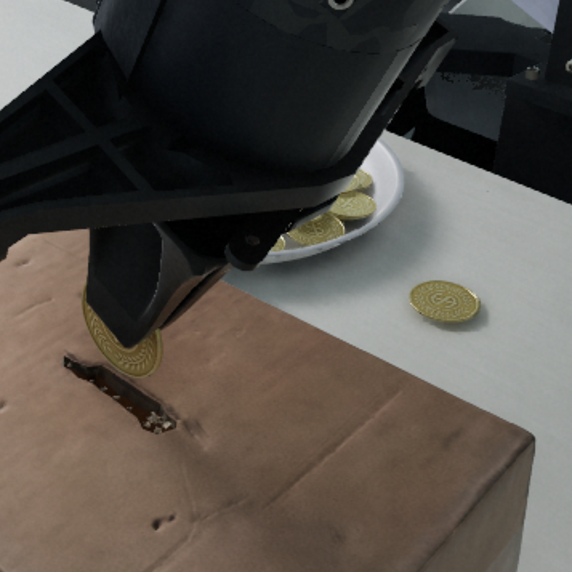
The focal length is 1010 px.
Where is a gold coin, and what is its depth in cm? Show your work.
Location: (426, 298)
Edges: (410, 301), (479, 301)
Size in the image = 479 − 410 = 69 px
Real size ≈ 3.5 cm
Distance from the camera = focal length × real size ÷ size in the image = 1010 × 3.5 ÷ 69 = 51.2 cm
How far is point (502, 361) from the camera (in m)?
0.480
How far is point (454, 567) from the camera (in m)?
0.268
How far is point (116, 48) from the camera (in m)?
0.223
